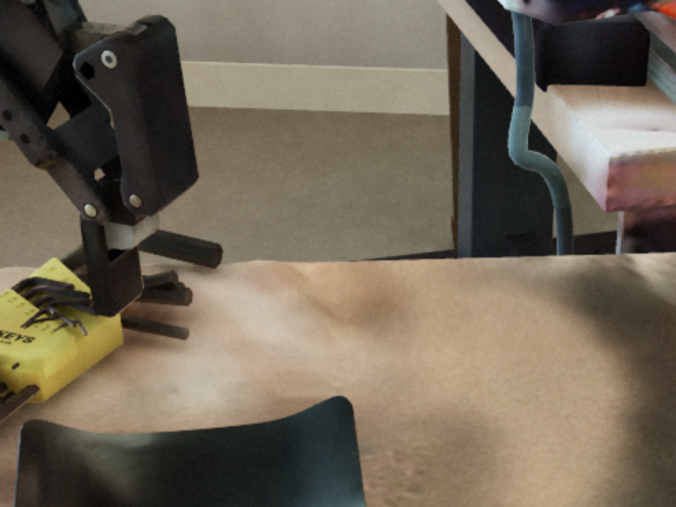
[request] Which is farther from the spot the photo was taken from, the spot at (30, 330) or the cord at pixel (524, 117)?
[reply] the cord at pixel (524, 117)
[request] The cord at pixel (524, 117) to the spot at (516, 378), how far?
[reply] approximately 7.7 in
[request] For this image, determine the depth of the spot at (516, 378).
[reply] approximately 20.6 in
